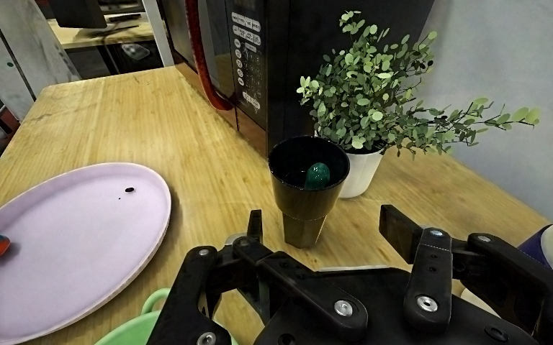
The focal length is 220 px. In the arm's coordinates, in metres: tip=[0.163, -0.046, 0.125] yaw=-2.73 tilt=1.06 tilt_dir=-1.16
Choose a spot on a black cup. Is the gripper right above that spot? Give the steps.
Black cup: pixel (301, 226)
Where the gripper would land: (304, 276)
Error right in the image ≈ -0.004 m
Error up in the image ≈ 0.031 m
Image right, in the arm's axes = (cos(yaw), sin(yaw)) = (cos(-2.73), sin(-2.73)) = (-0.916, -0.400)
Image up, in the arm's axes = (-sin(yaw), cos(yaw)) = (0.400, -0.916)
Move = error right * image right + error up * image up = -0.004 * (-0.916, -0.400) + 0.031 * (0.400, -0.916) = (0.016, -0.027) m
Goal = tip + move = (0.163, -0.046) + (0.016, -0.027) = (0.179, -0.073) m
Distance to move = sqrt(0.016^2 + (-0.027)^2) = 0.031 m
Lined up (within 0.02 m)? 0.031 >= 0.02, so no
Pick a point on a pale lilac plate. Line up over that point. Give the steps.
Pale lilac plate: pixel (83, 242)
Where the gripper would land: (304, 276)
Error right in the image ≈ -0.283 m
Error up in the image ≈ 0.054 m
Image right, in the arm's axes = (cos(yaw), sin(yaw)) = (cos(-2.73), sin(-2.73)) = (-0.916, -0.400)
Image up, in the arm's axes = (-sin(yaw), cos(yaw)) = (0.400, -0.916)
Move = error right * image right + error up * image up = -0.283 * (-0.916, -0.400) + 0.054 * (0.400, -0.916) = (0.281, 0.064) m
Goal = tip + move = (0.163, -0.046) + (0.281, 0.064) = (0.444, 0.018) m
Distance to move = sqrt(0.281^2 + 0.064^2) = 0.288 m
Lined up already (within 0.02 m)? 0.288 >= 0.02, so no
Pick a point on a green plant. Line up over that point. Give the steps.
Green plant: pixel (358, 144)
Where the gripper would land: (304, 276)
Error right in the image ≈ 0.054 m
Error up in the image ≈ 0.076 m
Image right, in the arm's axes = (cos(yaw), sin(yaw)) = (cos(-2.73), sin(-2.73)) = (-0.916, -0.400)
Image up, in the arm's axes = (-sin(yaw), cos(yaw)) = (0.400, -0.916)
Move = error right * image right + error up * image up = 0.054 * (-0.916, -0.400) + 0.076 * (0.400, -0.916) = (-0.019, -0.091) m
Goal = tip + move = (0.163, -0.046) + (-0.019, -0.091) = (0.144, -0.137) m
Distance to move = sqrt((-0.019)^2 + (-0.091)^2) = 0.093 m
Lined up already (within 0.02 m)? 0.093 >= 0.02, so no
